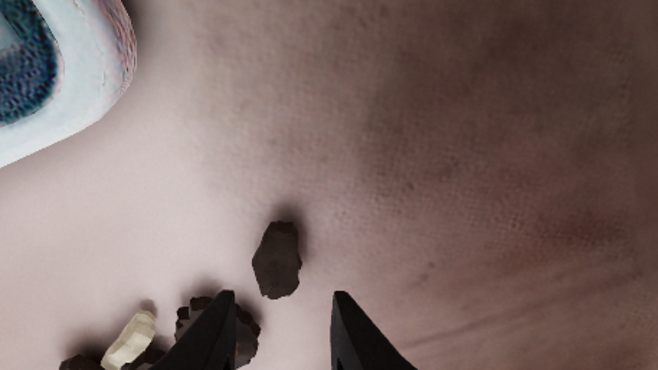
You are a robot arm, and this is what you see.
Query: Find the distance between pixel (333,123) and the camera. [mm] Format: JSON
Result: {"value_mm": 118}
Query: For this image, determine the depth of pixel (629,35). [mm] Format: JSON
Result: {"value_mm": 114}
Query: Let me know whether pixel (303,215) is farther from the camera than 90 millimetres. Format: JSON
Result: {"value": true}
